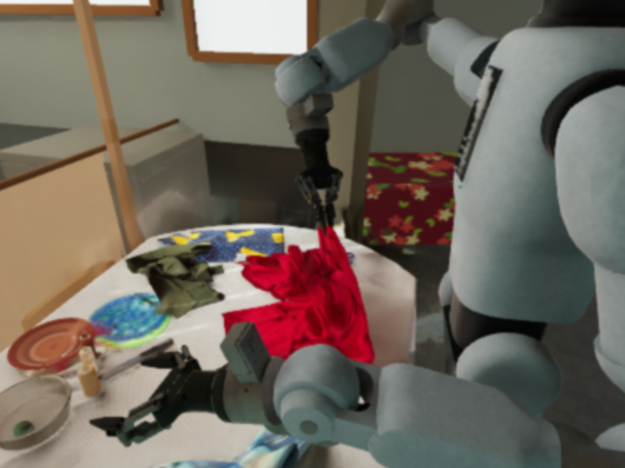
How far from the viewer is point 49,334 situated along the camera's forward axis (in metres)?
0.817

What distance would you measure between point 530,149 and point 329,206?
0.400 meters

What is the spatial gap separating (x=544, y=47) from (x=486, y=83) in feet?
0.357

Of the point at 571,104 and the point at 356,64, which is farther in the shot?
the point at 356,64

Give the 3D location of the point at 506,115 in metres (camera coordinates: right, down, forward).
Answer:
(0.221, -0.135, 0.460)

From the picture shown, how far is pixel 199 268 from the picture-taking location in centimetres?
102.8

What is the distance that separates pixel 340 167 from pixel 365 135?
0.495 feet

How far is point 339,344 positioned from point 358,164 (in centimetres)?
95.7

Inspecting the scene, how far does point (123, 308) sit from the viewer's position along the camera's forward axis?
90.1 centimetres

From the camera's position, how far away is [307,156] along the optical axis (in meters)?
0.775

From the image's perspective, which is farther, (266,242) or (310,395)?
(266,242)

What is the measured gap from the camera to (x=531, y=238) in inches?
19.31

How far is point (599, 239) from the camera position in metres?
0.319

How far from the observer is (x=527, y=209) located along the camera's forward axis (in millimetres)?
468

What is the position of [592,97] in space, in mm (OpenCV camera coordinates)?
(223, -109, 322)

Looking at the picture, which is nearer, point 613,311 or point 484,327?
point 613,311

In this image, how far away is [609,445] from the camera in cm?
42.5
